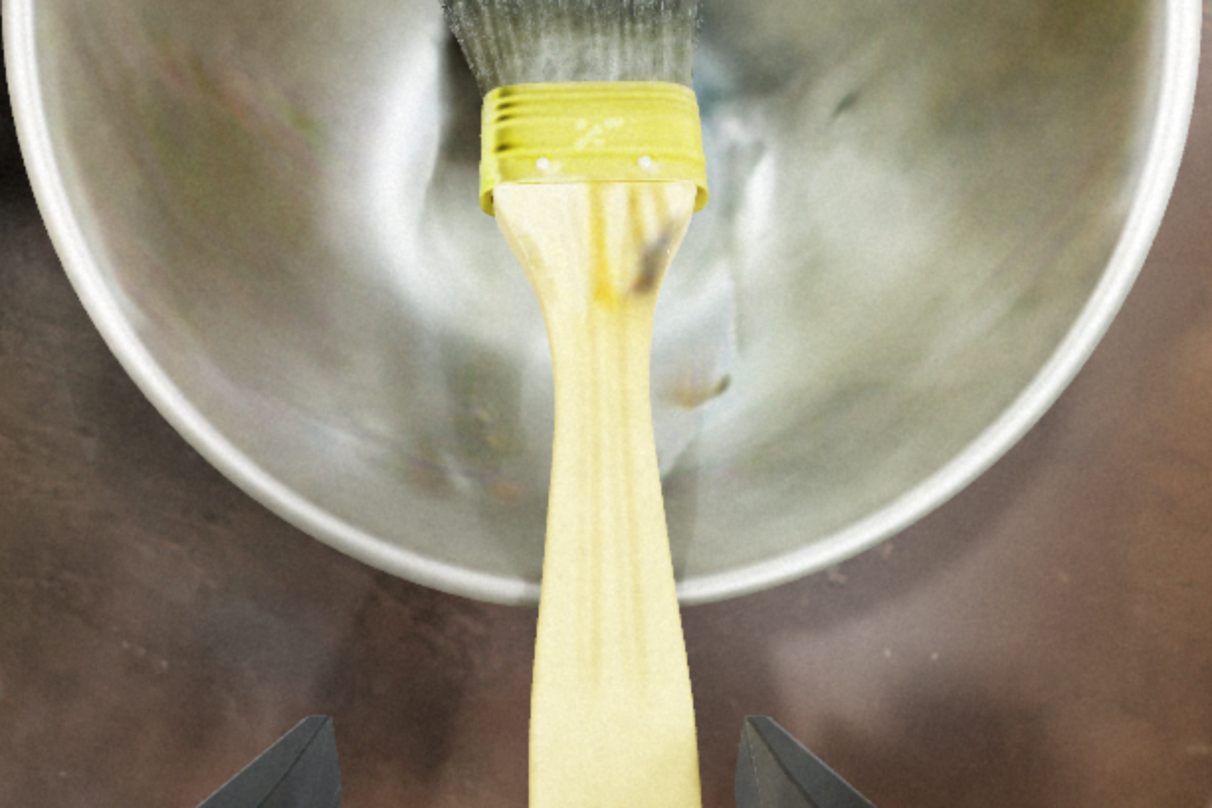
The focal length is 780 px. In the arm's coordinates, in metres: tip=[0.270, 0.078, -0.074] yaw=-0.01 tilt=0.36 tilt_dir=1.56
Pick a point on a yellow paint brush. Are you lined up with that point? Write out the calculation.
Yellow paint brush: pixel (612, 62)
Spot straight below the gripper: (537, 738)
Offset right in the picture ≈ 0.016 m
Offset up in the picture ≈ 0.118 m
Picture right, in the arm's axes = (cos(yaw), sin(yaw)) = (cos(-0.01), sin(-0.01)) = (1.000, -0.010)
Picture up, in the arm's axes = (-sin(yaw), cos(yaw)) = (0.010, 1.000)
Move = offset right · picture right + offset up · picture up = 0.016 · (1.000, -0.010) + 0.118 · (0.010, 1.000) = (0.017, 0.118) m
Goal = tip + move = (0.270, 0.078) + (0.017, 0.118) = (0.287, 0.196) m
Distance to move = √(0.017² + 0.118²) = 0.119 m
Lined up (within 0.02 m)? 0.119 ≥ 0.02, so no
